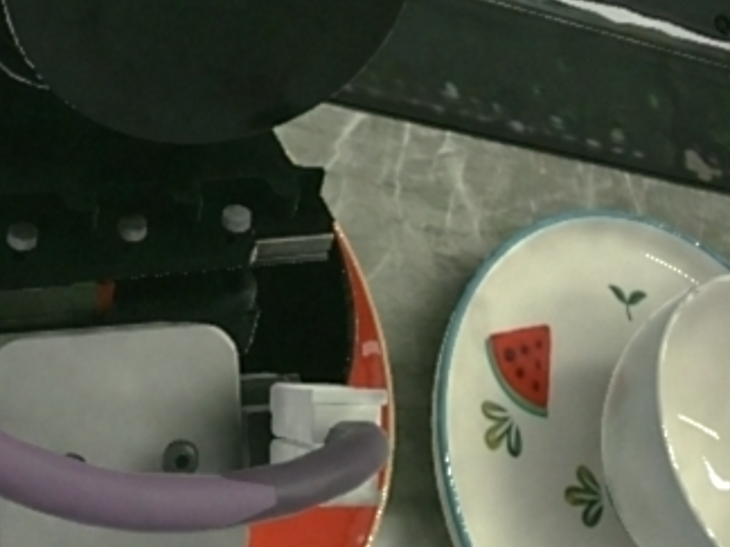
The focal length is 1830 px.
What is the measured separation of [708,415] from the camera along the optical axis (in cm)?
67.9

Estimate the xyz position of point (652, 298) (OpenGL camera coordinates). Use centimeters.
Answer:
(11.1, -1.0, -70.3)

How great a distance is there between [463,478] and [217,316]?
10.97 inches

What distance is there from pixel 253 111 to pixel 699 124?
54.6cm

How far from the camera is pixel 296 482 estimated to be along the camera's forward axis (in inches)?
9.49

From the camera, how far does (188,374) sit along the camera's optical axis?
0.299 metres

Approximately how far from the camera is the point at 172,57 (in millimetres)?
251

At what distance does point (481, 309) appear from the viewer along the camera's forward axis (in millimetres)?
645

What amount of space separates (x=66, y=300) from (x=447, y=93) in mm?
382

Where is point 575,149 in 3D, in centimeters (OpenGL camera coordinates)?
(8.4, 4.9, -73.0)

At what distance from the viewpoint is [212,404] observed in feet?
0.987

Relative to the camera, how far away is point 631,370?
0.611 metres

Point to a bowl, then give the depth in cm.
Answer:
(722, 401), 68.0 cm

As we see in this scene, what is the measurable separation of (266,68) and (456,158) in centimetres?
43.4

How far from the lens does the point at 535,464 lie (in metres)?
0.640
